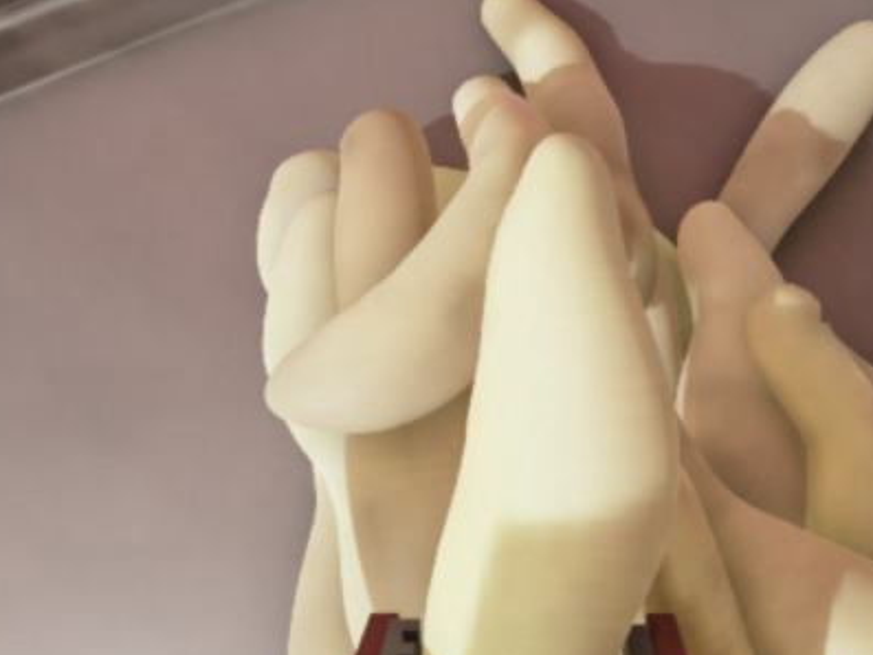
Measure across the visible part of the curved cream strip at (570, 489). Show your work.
Real span ~ 2.5 cm
Endpoints: (459, 474), (676, 505)
Span in pixels = sqrt((676 - 459)**2 + (505 - 474)**2) = 219 px
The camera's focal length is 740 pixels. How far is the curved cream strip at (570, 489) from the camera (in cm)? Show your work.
Depth = focal length * real span / span in pixels = 740 * 2.5 / 219 = 8.4 cm
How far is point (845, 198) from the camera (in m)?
0.24
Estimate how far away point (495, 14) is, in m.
0.26
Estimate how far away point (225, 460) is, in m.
0.23
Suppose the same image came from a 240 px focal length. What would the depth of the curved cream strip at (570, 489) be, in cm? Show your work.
Depth = focal length * real span / span in pixels = 240 * 2.5 / 219 = 2.7 cm
